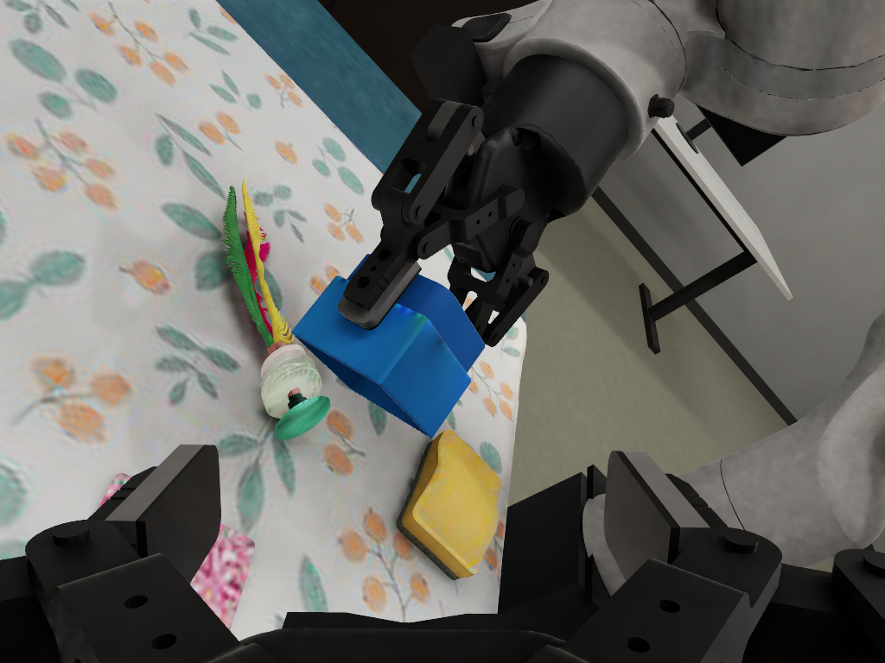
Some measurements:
(1) Give the fingertip-relative position of the yellow sponge at (x=459, y=495), gripper frame. I need it in centimetres. Count left and down and forward as positive.
Solution: (-2.5, +14.9, +30.2)
(2) Robot self-check: advance 8 centimetres in gripper direction; still short of the blue box at (x=409, y=347)?
Solution: Yep.
(3) how much further does the gripper need to advance to be level with the feather toy at (x=279, y=387)
I need it in centimetres.
Solution: 25.7
(4) how much further forward from the fingertips to pixel (x=325, y=427)
I need it in centimetres.
Solution: 29.6
(5) How far is it, along the gripper's heading, from the fingertips to pixel (x=419, y=344)? I need it in centimetres.
Solution: 13.8
